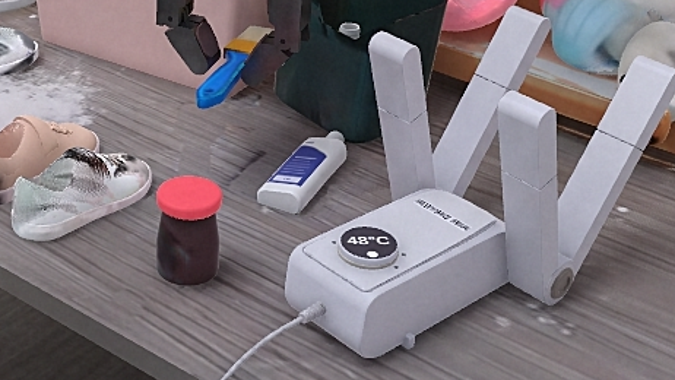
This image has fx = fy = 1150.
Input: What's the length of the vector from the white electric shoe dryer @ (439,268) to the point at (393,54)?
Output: 17.4 centimeters or so.
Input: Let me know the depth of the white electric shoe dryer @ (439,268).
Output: Maybe 92.1 centimeters.
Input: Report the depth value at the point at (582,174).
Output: The camera is 100.2 centimeters from the point at (582,174).
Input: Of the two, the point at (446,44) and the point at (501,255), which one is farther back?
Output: That's the point at (446,44).
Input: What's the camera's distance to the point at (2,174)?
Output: Its depth is about 104.8 centimeters.
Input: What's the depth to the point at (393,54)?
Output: 93.1 centimeters, roughly.
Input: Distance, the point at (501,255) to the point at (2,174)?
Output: approx 45.8 centimeters
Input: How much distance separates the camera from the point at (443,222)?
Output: The depth is 96.7 centimeters.
